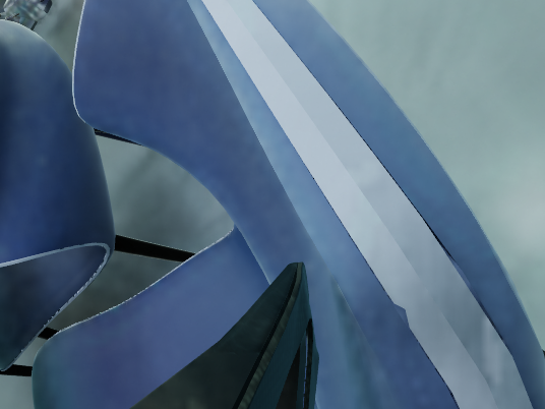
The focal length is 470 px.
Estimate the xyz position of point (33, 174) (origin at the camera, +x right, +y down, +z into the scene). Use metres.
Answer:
(-0.274, -0.031, 0.487)

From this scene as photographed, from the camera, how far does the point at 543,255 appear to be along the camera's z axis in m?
0.72

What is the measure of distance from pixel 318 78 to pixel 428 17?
3.373 ft

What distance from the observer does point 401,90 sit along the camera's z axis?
92.7 cm

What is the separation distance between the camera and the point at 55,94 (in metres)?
0.57

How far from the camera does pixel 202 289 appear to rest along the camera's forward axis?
506mm

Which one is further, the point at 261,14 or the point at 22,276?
the point at 22,276

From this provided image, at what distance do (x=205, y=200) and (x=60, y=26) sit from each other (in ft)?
3.81

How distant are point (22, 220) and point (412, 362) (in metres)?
0.51

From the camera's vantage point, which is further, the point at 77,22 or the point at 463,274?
the point at 77,22

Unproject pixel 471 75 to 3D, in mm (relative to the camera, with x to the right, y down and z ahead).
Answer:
(397, -263, 859)

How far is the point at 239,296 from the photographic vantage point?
0.48 meters

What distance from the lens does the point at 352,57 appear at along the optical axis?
0.180 feet

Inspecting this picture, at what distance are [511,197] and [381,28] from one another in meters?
0.48

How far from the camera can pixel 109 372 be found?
494mm

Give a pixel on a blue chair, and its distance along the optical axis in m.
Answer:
[25,255], 0.458 m

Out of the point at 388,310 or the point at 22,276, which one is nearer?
the point at 388,310

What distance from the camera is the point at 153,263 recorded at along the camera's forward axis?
44.71 inches
